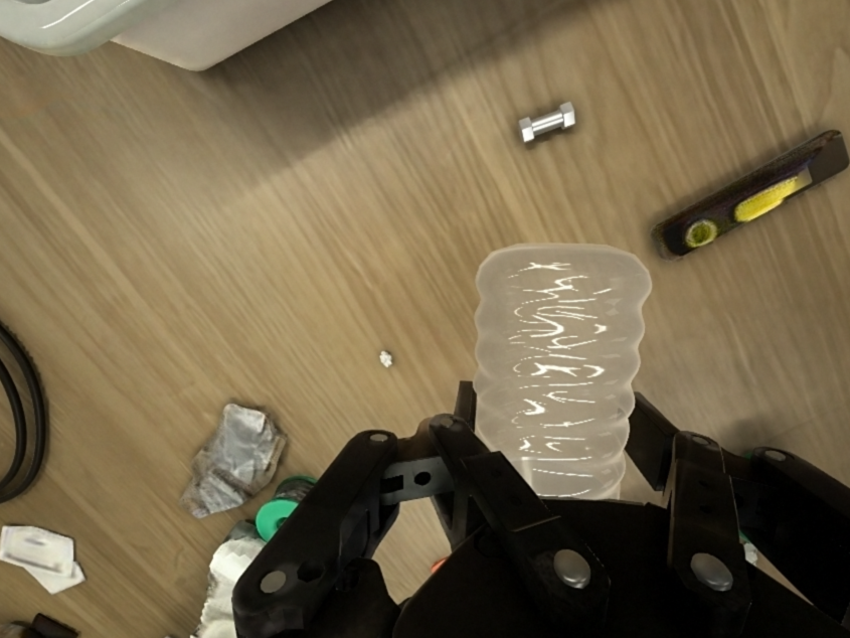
### Left or right of the claw is the black coiled cable @ (2, 374)?
Left.

### Left or right of the claw is the small plastic bag @ (239, 436)?
Left.

### in my own camera frame should I move up or down so I'm pointing straight at the small plastic bag @ (239, 436)
Down.

### Along the gripper's forward direction, how far do the fingertips have left to the small plastic bag @ (239, 436) (cm)?
9.7 centimeters.

### How far is the black coiled cable @ (2, 374) beyond where the jaws currently end, along the gripper axis (cm)?
9.3 centimeters.

